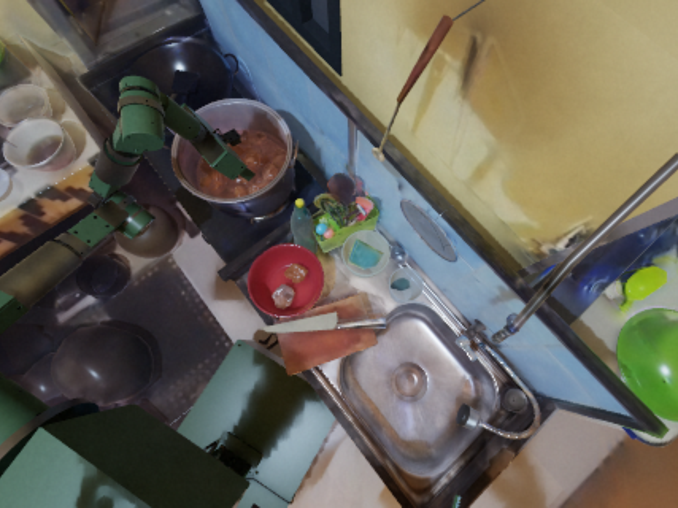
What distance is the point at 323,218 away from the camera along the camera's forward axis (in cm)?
86.7

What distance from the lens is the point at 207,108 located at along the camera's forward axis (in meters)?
0.90

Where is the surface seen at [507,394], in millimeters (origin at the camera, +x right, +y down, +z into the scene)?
(449, 374, 852)

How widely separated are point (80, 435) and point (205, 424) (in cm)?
93.9

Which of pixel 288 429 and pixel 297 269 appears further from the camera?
pixel 288 429

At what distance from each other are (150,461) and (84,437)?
0.10 m

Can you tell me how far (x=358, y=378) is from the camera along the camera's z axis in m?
0.98

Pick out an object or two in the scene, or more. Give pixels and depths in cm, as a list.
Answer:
- wooden cutting board (305, 350): 84.9 cm
- large silver pot (261, 200): 87.6 cm
- red plastic bowl (273, 261): 94.5 cm
- flexible faucet spout (467, 411): 75.6 cm
- hanging ladle (413, 75): 46.6 cm
- green plastic container (672, 343): 68.3 cm

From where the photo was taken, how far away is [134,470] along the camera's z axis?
1.585ft

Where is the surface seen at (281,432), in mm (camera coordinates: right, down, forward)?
(-218, 695, 1304)

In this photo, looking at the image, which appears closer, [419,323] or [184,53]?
[419,323]

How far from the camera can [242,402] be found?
1.34 metres

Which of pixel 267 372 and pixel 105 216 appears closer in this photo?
pixel 105 216

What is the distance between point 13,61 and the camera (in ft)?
3.60

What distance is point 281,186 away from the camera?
0.90 metres

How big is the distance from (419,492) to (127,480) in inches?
26.04

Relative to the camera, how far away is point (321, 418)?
4.305 ft

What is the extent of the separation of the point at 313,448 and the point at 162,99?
1251mm
